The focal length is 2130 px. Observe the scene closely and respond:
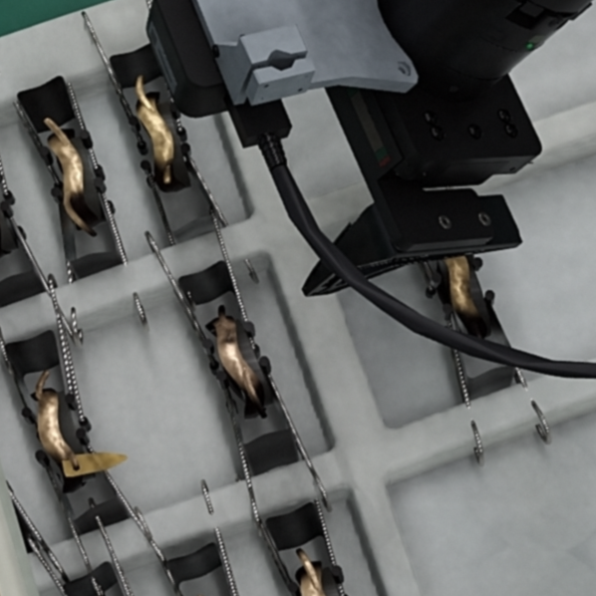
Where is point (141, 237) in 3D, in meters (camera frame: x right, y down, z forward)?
(-0.066, -0.025, 0.897)

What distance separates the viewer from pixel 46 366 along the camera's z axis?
34.55 inches

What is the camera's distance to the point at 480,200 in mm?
764

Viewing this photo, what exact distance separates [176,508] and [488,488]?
0.13m

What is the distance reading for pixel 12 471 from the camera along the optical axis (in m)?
0.87

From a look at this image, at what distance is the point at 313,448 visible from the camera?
2.841 feet

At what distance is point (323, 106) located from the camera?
0.91 metres

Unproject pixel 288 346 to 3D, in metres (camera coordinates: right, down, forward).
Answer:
(-0.004, 0.020, 0.879)

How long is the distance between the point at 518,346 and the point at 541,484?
5.8cm

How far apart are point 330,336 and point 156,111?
0.380 ft

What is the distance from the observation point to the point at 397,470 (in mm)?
841

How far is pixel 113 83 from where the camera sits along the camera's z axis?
2.949 ft

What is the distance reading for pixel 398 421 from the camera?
2.846 feet

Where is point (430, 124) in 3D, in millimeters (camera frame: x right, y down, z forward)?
(45, -59, 723)

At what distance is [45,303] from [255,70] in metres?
0.23

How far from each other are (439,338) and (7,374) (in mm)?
265

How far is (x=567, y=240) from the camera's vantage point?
0.89 meters
